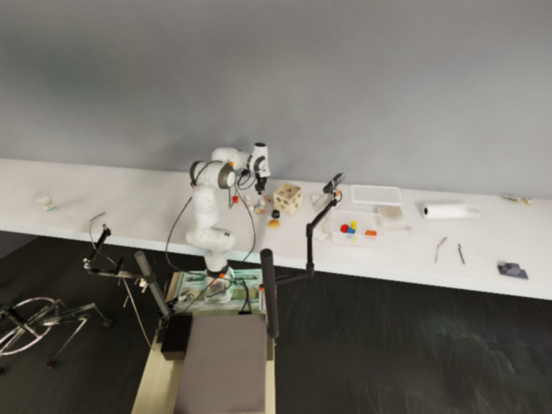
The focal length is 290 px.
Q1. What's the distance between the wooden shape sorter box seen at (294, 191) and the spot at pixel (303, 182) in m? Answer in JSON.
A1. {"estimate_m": 0.33}

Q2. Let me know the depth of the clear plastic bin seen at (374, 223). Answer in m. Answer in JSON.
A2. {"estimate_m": 1.78}

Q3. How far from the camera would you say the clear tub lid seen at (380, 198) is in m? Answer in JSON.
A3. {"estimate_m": 2.04}

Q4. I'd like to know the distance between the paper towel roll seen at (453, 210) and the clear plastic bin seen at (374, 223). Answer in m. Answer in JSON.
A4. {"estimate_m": 0.50}

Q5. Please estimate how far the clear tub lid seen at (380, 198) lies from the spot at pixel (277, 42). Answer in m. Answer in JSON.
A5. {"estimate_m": 1.20}

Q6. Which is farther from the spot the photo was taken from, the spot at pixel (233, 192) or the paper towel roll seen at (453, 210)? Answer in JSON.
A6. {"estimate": "spot at pixel (233, 192)"}

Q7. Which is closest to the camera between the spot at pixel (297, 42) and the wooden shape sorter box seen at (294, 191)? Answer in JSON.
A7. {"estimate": "spot at pixel (297, 42)"}

